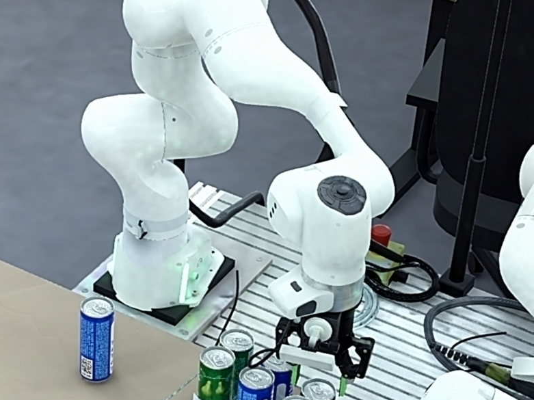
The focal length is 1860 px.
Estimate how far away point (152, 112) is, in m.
3.008
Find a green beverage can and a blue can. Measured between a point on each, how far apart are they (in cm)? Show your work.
Green beverage can: pixel (222, 368), depth ~ 271.5 cm
Blue can: pixel (262, 381), depth ~ 269.8 cm
Gap across the image ~ 6.1 cm
Depth gap = 271.5 - 269.8 = 1.7 cm
Straight-line distance = sqrt(gap across the image**2 + depth gap**2) = sqrt(6.1**2 + 1.7**2) = 6.3 cm
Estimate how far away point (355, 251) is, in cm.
249.7
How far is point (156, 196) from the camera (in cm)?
308.4
